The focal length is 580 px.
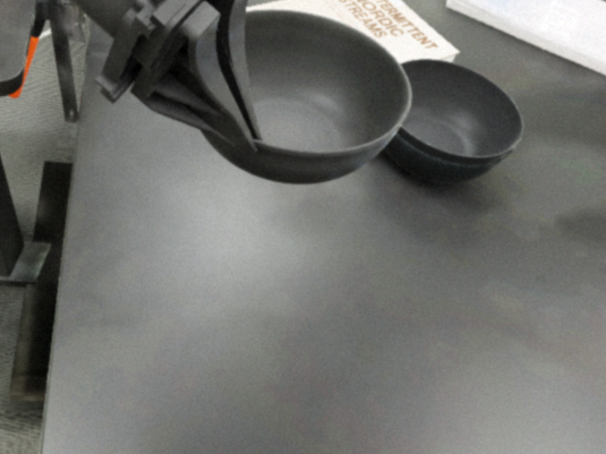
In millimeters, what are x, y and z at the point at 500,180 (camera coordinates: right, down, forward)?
(248, -58, 747)

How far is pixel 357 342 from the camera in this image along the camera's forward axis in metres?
0.559

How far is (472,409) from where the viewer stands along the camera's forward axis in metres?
0.542

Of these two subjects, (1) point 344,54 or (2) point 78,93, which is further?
(2) point 78,93

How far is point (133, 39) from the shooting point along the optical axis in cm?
29.3

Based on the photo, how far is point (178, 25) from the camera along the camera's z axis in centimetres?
28.8

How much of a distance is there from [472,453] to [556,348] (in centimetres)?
16.1

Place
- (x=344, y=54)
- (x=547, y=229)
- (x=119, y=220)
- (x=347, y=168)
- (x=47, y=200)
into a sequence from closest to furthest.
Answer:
(x=347, y=168) < (x=344, y=54) < (x=119, y=220) < (x=547, y=229) < (x=47, y=200)

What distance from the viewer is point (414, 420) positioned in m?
0.522

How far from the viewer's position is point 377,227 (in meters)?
0.656

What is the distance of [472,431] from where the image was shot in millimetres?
528

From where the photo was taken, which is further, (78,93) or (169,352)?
(78,93)

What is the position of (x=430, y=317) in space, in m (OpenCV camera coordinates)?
(0.130, 0.092, 0.595)

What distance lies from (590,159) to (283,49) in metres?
0.514

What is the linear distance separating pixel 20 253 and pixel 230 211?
0.806 metres

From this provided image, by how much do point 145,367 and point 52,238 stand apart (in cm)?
89.3

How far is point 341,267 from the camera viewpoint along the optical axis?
611 millimetres
